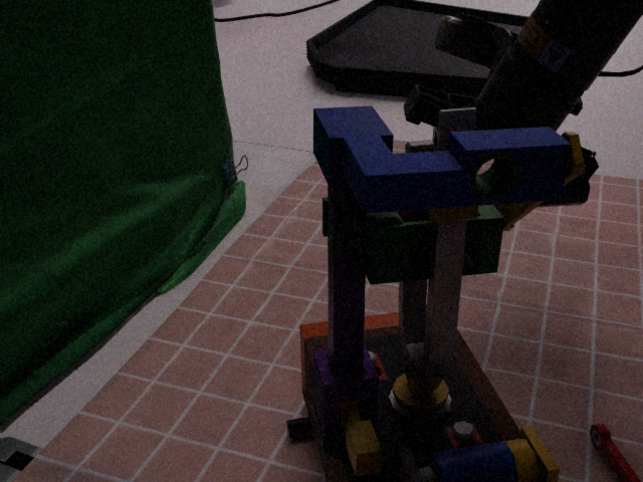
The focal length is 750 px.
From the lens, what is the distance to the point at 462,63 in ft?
3.97

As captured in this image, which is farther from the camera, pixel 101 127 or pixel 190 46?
pixel 190 46

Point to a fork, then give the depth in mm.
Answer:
[427, 356], 380 mm

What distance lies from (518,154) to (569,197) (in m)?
0.06

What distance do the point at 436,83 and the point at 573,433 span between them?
0.70 m

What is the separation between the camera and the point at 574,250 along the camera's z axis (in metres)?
0.73

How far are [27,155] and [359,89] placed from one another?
69.7 cm

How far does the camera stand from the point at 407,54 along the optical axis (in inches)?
49.55

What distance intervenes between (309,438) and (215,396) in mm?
84

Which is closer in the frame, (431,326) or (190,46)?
(431,326)

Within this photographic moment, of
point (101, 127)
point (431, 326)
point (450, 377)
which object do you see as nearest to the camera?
point (431, 326)

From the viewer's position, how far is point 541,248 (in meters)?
0.74

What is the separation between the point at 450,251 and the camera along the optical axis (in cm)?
34.9

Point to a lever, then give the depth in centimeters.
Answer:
(621,466), 47.0 centimeters

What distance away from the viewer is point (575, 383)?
22.08 inches

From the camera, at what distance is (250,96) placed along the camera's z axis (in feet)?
3.82

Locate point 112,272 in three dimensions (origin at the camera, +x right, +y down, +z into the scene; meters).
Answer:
(-0.176, 0.027, 0.627)

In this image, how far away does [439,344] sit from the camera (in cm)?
37.5

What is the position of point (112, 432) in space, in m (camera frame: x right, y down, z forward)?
(-0.147, 0.134, 0.522)
